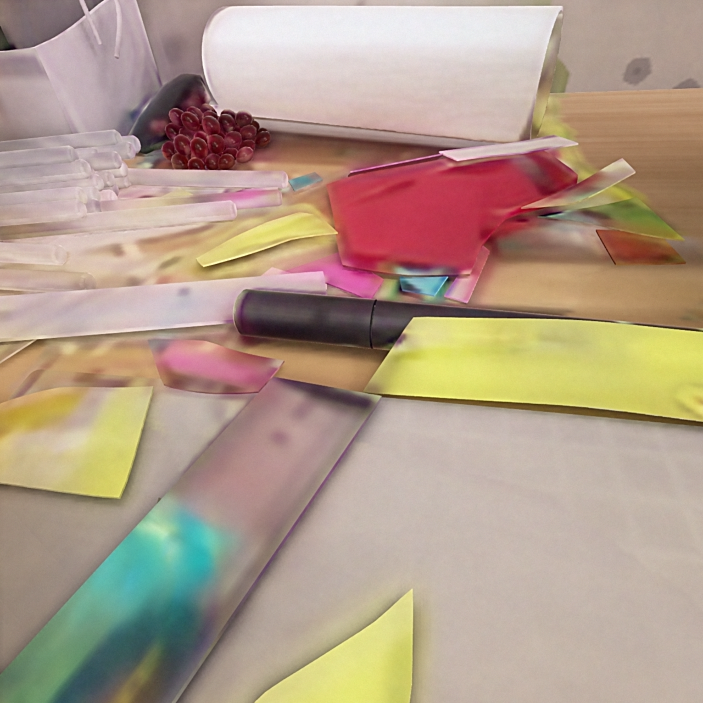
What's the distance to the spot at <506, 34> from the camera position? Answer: Around 176 millimeters.
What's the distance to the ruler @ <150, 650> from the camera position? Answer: Around 68 millimeters.
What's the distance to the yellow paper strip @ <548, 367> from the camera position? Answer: Around 98 millimeters.
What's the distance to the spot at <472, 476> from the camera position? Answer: Around 89 millimeters.
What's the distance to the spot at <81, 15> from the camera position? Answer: Around 242 millimeters.
